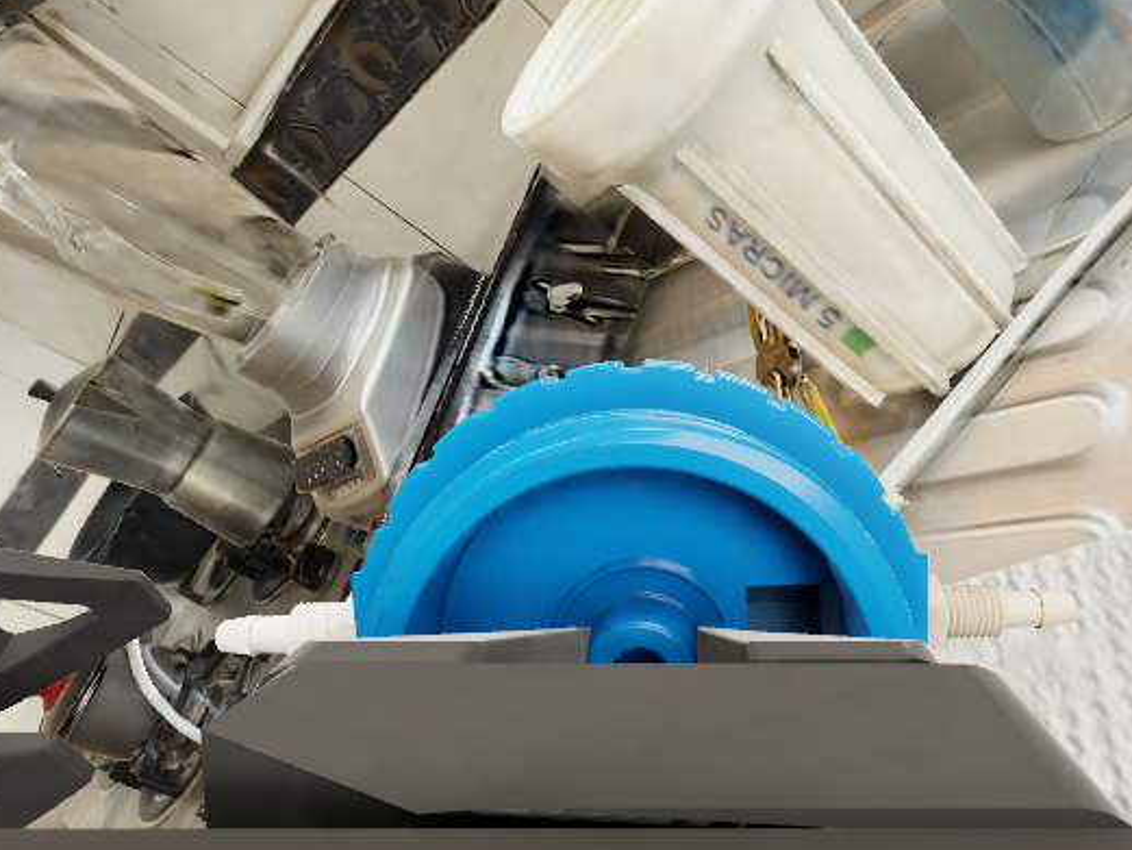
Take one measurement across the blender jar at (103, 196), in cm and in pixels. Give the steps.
Real size ≈ 11.5 cm
Edge pixels: (47, 269), (162, 122)
Size in the image = √((162 - 47)² + (269 - 122)²) = 187 px
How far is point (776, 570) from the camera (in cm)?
15.1
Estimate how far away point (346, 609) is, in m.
0.16
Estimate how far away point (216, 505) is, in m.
0.82
